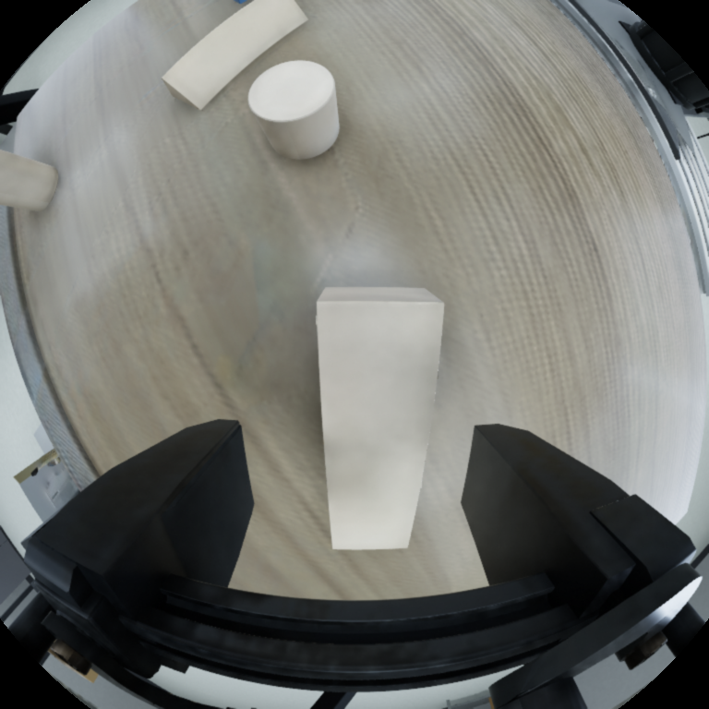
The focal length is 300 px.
1. I need to line up with pixel <294, 117>. How far sideways?
Left 1.9 centimetres
2. Which sits nearest the claw tips: the short wooden cylinder at <299, 134> or the long wooden block at <378, 405>?
The long wooden block
3. How far is pixel <294, 117> beyond where the jaws currently end, along the gripper axis?
2.4 centimetres
4. If you want to line up with pixel <256, 132>, is it a left or a right move?
Left
5. Q: lateral offset of pixel <460, 303> from the end effector's fingertips.
Right 4.1 centimetres
6. How far ahead, along the approach direction, is pixel <460, 303> from the gripper fingers?
5.5 centimetres
7. Tell me how far into the scene pixel <256, 132> sits, measured from the camera.
10.0 centimetres
